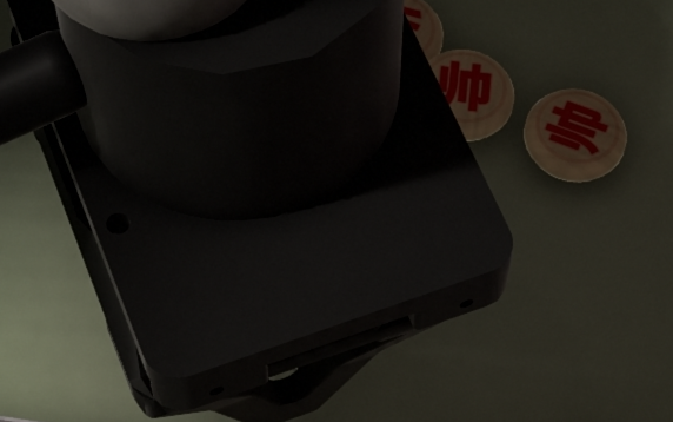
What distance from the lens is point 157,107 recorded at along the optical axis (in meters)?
0.338

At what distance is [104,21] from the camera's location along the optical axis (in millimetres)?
324

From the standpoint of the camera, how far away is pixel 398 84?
37.0cm

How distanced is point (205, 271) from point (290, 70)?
1.83 inches

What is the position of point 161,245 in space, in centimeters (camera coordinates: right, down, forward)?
(-2.9, 0.6, 36.3)

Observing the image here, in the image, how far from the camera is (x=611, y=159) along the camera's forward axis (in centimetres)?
55.6

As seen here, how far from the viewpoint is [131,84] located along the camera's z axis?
33.7 cm

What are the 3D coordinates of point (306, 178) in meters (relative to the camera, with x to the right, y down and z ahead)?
(-0.005, -0.005, 0.359)

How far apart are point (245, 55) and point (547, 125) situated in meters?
0.242

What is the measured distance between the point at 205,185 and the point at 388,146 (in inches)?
1.39

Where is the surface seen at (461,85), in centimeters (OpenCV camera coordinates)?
(3.3, -3.3, 56.4)

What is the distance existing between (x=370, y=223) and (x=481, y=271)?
2.1cm

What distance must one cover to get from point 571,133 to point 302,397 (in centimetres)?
14.5

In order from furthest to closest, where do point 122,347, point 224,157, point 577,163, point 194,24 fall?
point 577,163 → point 122,347 → point 224,157 → point 194,24

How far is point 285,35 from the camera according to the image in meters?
0.330

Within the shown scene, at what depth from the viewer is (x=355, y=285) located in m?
0.359

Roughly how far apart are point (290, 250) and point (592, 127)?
0.213 metres

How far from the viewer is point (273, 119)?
340 mm

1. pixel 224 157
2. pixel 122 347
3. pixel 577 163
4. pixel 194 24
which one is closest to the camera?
pixel 194 24

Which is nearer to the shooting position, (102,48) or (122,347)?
(102,48)

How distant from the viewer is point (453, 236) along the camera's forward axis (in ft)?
1.194

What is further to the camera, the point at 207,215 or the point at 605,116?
the point at 605,116

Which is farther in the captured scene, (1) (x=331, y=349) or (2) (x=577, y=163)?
(2) (x=577, y=163)
